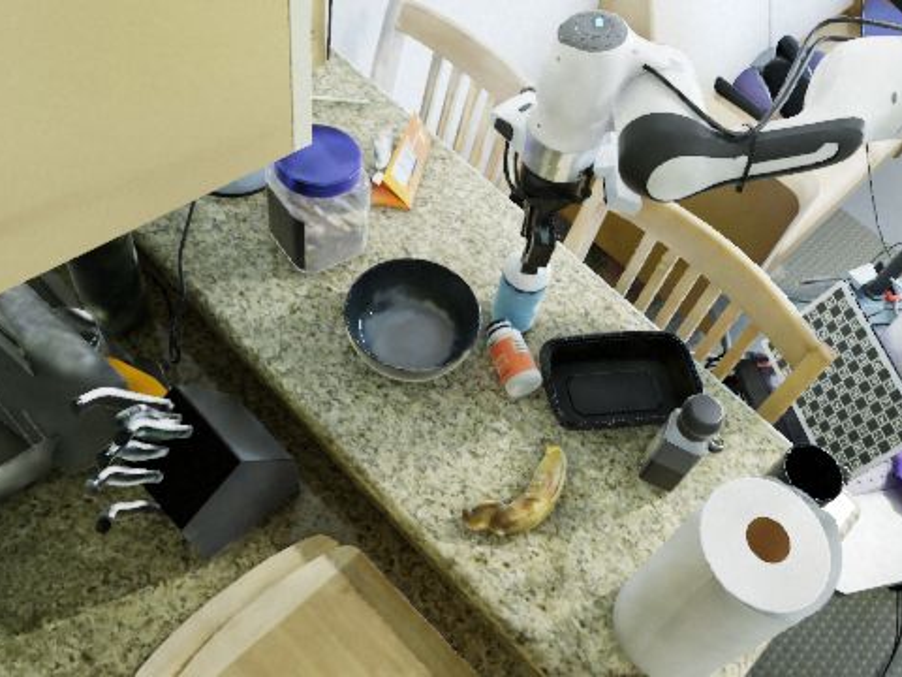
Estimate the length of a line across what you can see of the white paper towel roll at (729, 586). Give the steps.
Real span ≈ 13.5 cm
Edge pixels: (674, 531), (777, 634)
Apparent span = sqrt((777 - 674)^2 + (634 - 531)^2) = 146 px
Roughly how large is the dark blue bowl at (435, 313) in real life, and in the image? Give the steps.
Real span ≈ 18.2 cm
Edge pixels: (344, 319), (480, 319)
Apparent span = 480 - 344 = 136 px
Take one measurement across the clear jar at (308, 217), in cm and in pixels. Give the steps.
Real span ≈ 13.8 cm
Edge pixels: (269, 217), (367, 217)
Apparent span = 367 - 269 = 98 px
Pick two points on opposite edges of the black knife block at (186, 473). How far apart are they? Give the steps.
Real span ≈ 17.3 cm
Edge pixels: (184, 385), (188, 539)
Apparent span = sqrt((188 - 184)^2 + (539 - 385)^2) = 154 px
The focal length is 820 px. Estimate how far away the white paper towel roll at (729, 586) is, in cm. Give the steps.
Distance = focal length * real span / apparent span = 820 * 13.5 / 146 = 75.8 cm
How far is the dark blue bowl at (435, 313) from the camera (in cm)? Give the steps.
Distance = focal length * real span / apparent span = 820 * 18.2 / 136 = 109.7 cm
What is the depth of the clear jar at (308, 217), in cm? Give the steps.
Distance = focal length * real span / apparent span = 820 * 13.8 / 98 = 115.5 cm
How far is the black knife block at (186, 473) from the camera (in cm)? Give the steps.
Distance = focal length * real span / apparent span = 820 * 17.3 / 154 = 92.1 cm
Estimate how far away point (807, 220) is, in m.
2.27
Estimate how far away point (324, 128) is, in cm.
111.1
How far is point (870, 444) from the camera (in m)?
1.35
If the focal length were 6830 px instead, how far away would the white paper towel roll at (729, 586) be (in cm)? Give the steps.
Distance = focal length * real span / apparent span = 6830 * 13.5 / 146 = 631.5 cm
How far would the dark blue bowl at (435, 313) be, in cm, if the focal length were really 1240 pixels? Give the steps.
Distance = focal length * real span / apparent span = 1240 * 18.2 / 136 = 165.9 cm
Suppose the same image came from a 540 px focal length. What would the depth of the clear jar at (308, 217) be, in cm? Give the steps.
Distance = focal length * real span / apparent span = 540 * 13.8 / 98 = 76.0 cm
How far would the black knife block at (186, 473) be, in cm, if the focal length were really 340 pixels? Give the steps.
Distance = focal length * real span / apparent span = 340 * 17.3 / 154 = 38.2 cm
